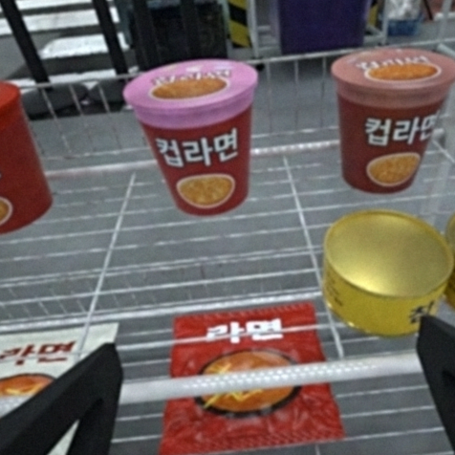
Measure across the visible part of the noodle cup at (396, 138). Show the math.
Real size ≈ 12.2 cm
Opposite edges: (396, 48), (396, 192)
Size in the image = 192 − 48 = 144 px
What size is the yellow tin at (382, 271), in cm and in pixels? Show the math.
Real size ≈ 8.4 cm
Opposite edges: (362, 333), (402, 213)
Size in the image = √((402 − 362)² + (333 − 213)²) = 126 px
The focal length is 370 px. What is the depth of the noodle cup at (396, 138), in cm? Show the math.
Depth = focal length × real size ÷ size in the image = 370 × 12.2 ÷ 144 = 31.3 cm
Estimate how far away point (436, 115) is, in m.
0.29
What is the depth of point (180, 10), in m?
1.50
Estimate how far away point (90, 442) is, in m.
0.09
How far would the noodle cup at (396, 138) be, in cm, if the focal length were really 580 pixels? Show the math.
Depth = focal length × real size ÷ size in the image = 580 × 12.2 ÷ 144 = 49.1 cm
